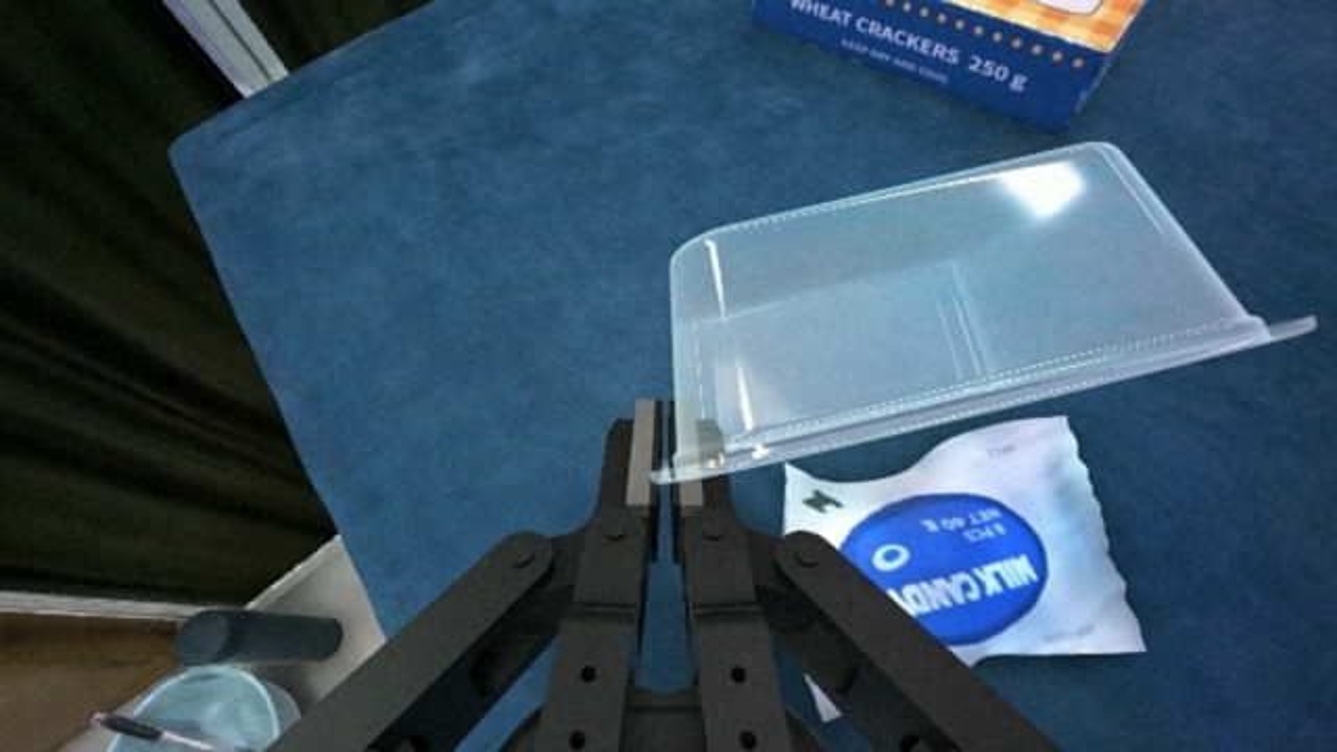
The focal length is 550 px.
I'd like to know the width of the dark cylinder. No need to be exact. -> About 0.07 meters.
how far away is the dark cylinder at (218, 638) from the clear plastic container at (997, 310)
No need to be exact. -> About 0.90 meters.
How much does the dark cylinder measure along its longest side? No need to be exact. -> About 0.24 meters.
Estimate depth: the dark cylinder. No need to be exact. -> About 0.68 meters.
